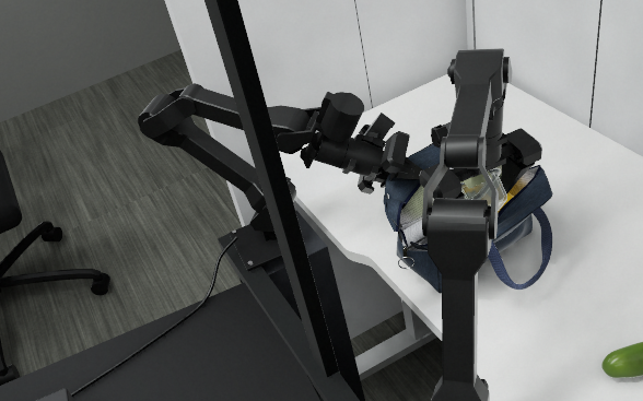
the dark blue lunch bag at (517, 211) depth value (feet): 3.8
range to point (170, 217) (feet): 9.2
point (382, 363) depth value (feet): 6.7
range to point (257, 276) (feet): 4.3
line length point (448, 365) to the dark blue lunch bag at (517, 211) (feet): 1.2
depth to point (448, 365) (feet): 2.9
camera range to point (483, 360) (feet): 3.6
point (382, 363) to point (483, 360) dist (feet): 3.1
